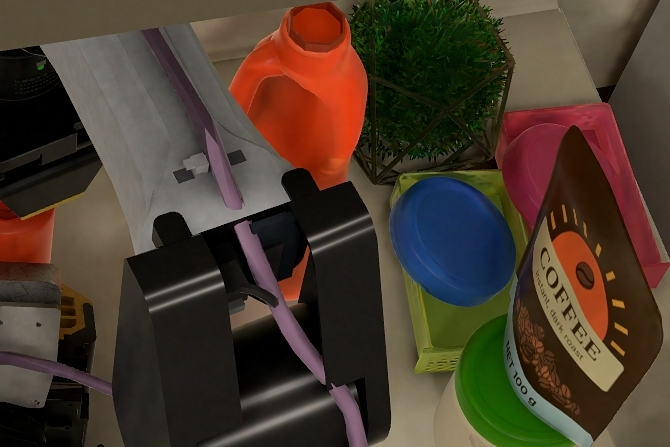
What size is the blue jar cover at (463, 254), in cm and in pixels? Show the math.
True span ≈ 8.4 cm
Edges: (408, 188), (496, 294)
Span in pixels = √((496 - 408)² + (294 - 188)²) = 138 px
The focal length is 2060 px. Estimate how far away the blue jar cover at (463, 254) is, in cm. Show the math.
Depth = focal length · true span / span in pixels = 2060 · 8.4 / 138 = 125.4 cm
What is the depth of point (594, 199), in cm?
103.8
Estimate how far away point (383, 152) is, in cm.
130.6
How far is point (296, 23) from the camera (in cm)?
108.4
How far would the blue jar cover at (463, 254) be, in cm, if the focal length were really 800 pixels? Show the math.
Depth = focal length · true span / span in pixels = 800 · 8.4 / 138 = 48.7 cm
